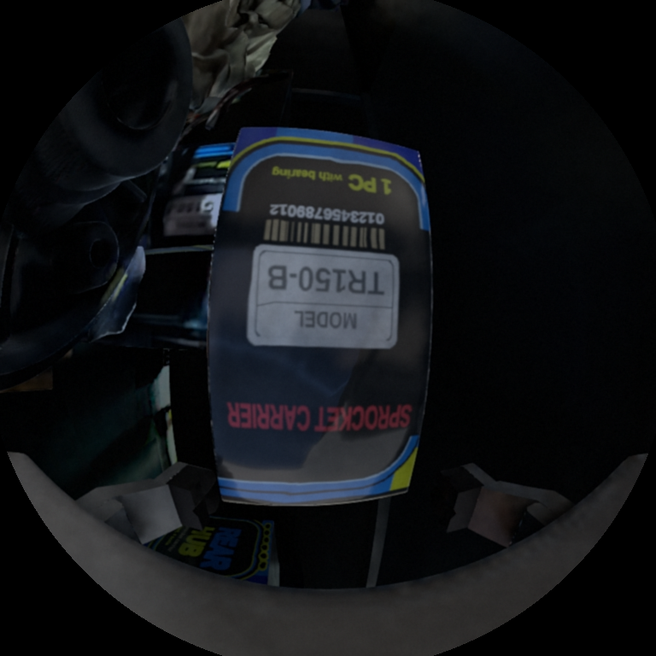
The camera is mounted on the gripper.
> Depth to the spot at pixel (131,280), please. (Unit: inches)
That's 3.8 in.
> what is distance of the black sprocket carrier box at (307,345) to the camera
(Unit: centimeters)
Somewhere near 7.3 cm.
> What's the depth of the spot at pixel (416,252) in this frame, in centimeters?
It's about 7.5 cm away.
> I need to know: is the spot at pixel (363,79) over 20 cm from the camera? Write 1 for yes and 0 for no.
1
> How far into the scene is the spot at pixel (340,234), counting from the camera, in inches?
Looks like 2.9 in.
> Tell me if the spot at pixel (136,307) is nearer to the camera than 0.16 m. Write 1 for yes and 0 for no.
1
